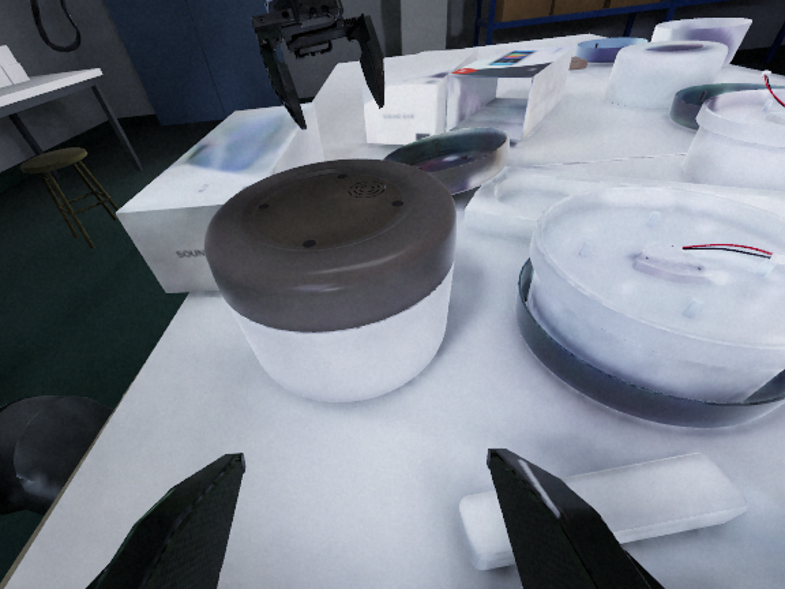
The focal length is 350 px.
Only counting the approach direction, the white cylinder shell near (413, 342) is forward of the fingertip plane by thirteen centimetres.
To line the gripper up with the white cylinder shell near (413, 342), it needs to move three centimetres right.
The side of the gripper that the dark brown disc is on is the left.
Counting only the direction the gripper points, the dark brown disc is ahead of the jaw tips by twelve centimetres.
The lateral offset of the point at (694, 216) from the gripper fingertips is twenty-six centimetres right.
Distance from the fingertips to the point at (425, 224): fourteen centimetres.
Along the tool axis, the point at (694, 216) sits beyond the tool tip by twenty centimetres.
